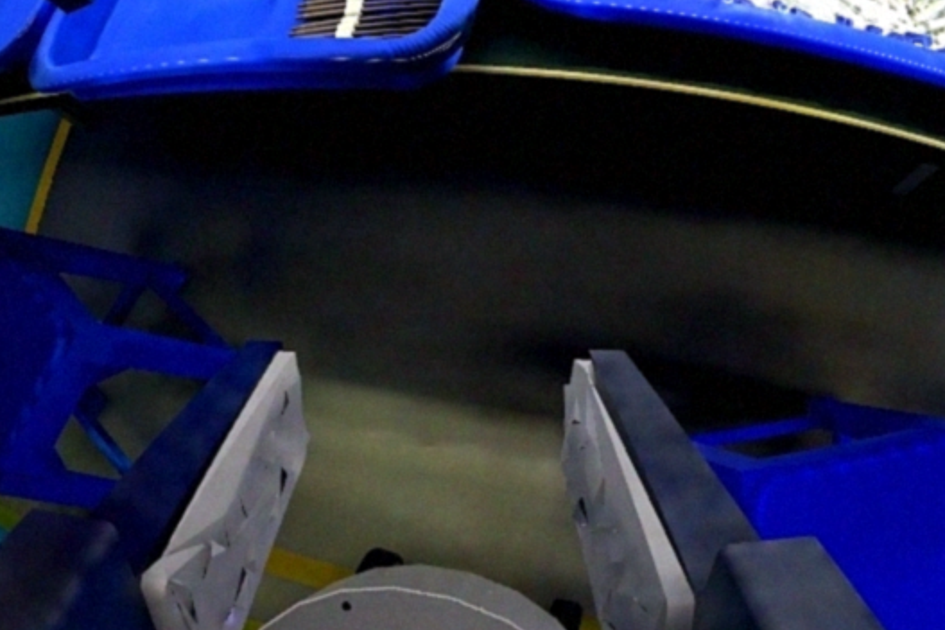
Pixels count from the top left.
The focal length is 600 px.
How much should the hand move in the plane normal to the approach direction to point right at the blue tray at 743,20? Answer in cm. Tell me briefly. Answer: Move 13.3cm to the right and 8.1cm up.
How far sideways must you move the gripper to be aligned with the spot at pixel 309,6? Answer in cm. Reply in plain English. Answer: 8.4cm to the left to line up with the spot at pixel 309,6.
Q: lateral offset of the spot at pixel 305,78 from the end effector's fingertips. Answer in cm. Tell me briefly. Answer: For the spot at pixel 305,78: 7.8cm to the left.
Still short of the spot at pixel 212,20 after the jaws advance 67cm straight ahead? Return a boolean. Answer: False
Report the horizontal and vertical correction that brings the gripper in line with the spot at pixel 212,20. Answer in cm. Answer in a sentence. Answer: Move 15.5cm to the left and 9.7cm up to align with the spot at pixel 212,20.
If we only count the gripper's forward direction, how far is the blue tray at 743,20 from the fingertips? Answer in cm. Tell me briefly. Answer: It's 20.5cm.
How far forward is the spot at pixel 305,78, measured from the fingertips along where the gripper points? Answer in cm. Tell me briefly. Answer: Around 25.4cm to go.
